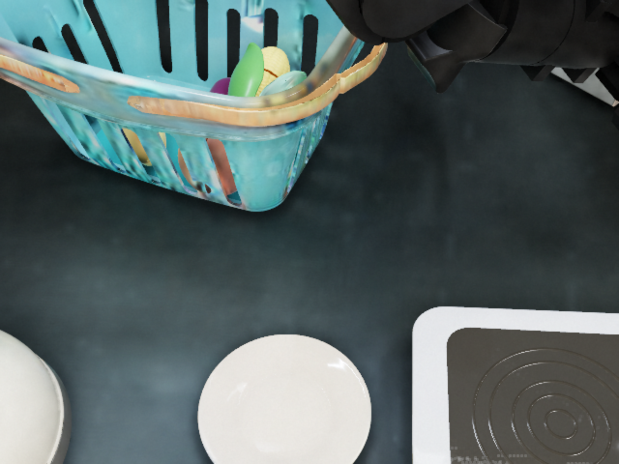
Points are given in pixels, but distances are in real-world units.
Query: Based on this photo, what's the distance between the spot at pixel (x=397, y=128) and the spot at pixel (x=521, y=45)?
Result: 202 mm
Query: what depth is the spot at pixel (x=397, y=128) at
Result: 556 mm
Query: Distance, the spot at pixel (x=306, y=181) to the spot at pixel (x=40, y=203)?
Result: 196 mm
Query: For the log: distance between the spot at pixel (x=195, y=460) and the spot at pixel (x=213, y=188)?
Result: 184 mm
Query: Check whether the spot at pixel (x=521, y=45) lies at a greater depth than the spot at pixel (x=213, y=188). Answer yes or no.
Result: no
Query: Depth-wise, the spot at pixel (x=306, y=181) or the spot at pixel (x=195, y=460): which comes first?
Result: the spot at pixel (x=195, y=460)
